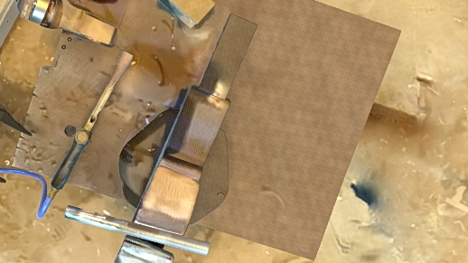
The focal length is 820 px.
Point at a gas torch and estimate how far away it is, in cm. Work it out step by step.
Position in the image: (66, 164)
Edges: (49, 198), (127, 52)
Size in pixels = √((127 - 49)² + (198 - 52)²) = 166 px
Physical size ≈ 31.5 cm
Distance = focal length × physical size / size in pixels = 820 × 31.5 / 166 = 155.6 cm
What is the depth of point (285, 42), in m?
1.554
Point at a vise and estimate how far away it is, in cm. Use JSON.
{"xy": [159, 184], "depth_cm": 145.0}
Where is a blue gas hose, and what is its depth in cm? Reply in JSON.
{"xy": [47, 201], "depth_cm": 157.0}
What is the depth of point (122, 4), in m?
1.546
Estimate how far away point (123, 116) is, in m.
1.580
